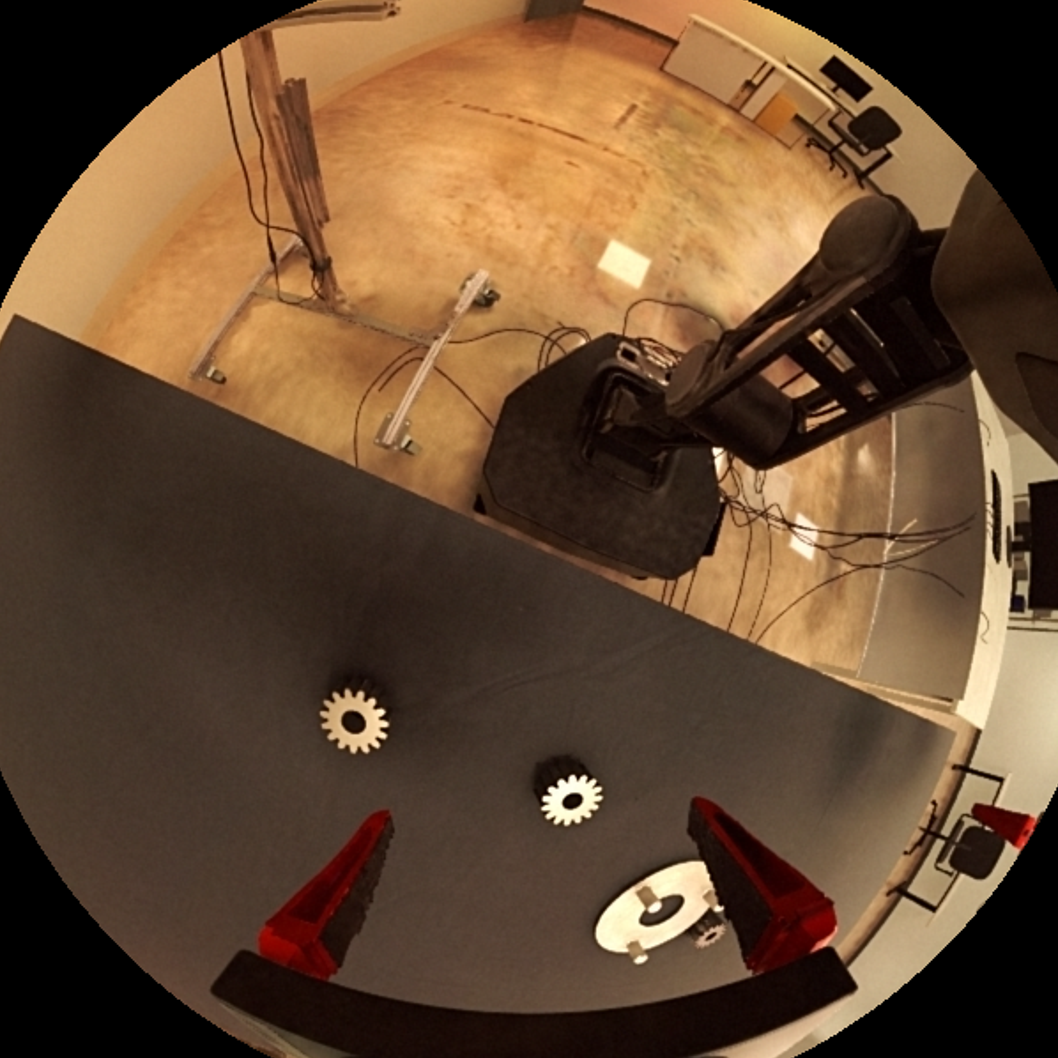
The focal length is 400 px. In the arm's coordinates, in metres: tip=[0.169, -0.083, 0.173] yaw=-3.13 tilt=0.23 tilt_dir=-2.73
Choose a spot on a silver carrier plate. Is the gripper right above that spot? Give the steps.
Silver carrier plate: at (627, 908)
Going straight down, the gripper lands at: (491, 691)
Offset right in the picture ≈ 0.111 m
Offset up in the picture ≈ -0.238 m
Picture right, in the arm's axes = (cos(yaw), sin(yaw)) = (cos(-3.13), sin(-3.13)) = (-1.000, -0.012)
Picture up, in the arm's axes = (-sin(yaw), cos(yaw)) = (0.012, -1.000)
Move = offset right * picture right + offset up * picture up = 0.111 * (-1.000, -0.012) + (-0.238) * (0.012, -1.000) = (-0.114, 0.237) m
Target = tip + move = (0.169, -0.083) + (-0.114, 0.237) = (0.055, 0.154) m
Length of the move = sqrt((-0.114)^2 + 0.237^2) = 0.263 m
Lined up (within 0.02 m)? 0.263 >= 0.02, so no
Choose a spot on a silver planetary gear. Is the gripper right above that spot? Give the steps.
Silver planetary gear: at (577, 786)
Going straight down, the gripper lands at: (491, 691)
Offset right in the picture ≈ 0.050 m
Offset up in the picture ≈ -0.066 m
Picture right, in the arm's axes = (cos(yaw), sin(yaw)) = (cos(-3.13), sin(-3.13)) = (-1.000, -0.012)
Picture up, in the arm's axes = (-sin(yaw), cos(yaw)) = (0.012, -1.000)
Move = offset right * picture right + offset up * picture up = 0.050 * (-1.000, -0.012) + (-0.066) * (0.012, -1.000) = (-0.051, 0.065) m
Target = tip + move = (0.169, -0.083) + (-0.051, 0.065) = (0.118, -0.018) m
Length of the move = sqrt((-0.051)^2 + 0.065^2) = 0.083 m
Lined up (within 0.02 m)? 0.083 >= 0.02, so no
